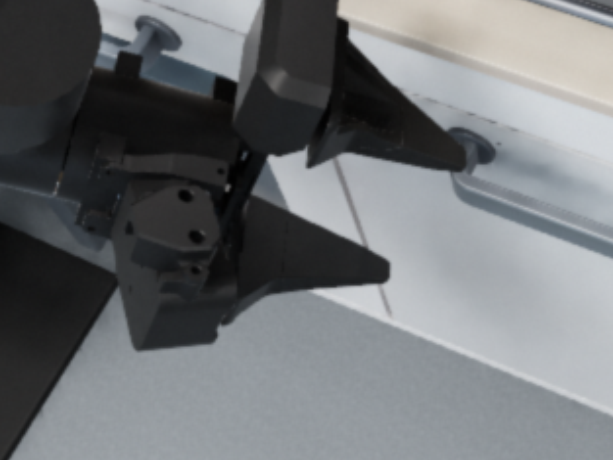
I'm wondering how far the point at (478, 402) is from the point at (190, 412). (in cm) No need to be exact. Return JSON.
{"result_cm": 24}
What depth would a depth sensor at the camera report for the point at (106, 112) (cm)? No need to be exact. Return JSON.
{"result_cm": 53}
The point at (87, 192) vs the point at (441, 210): is the first one farther from the camera? Return JSON.
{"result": false}
Is the camera closer to the point at (157, 318) than to the point at (478, 402)? Return JSON.
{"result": true}
Which is the closer of the two, the point at (89, 94) or the point at (190, 412)? Return JSON.
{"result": "point at (89, 94)"}
Find the distance between the point at (106, 112) and the point at (441, 210). (in cm) No need to be exact. Return JSON.
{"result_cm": 29}
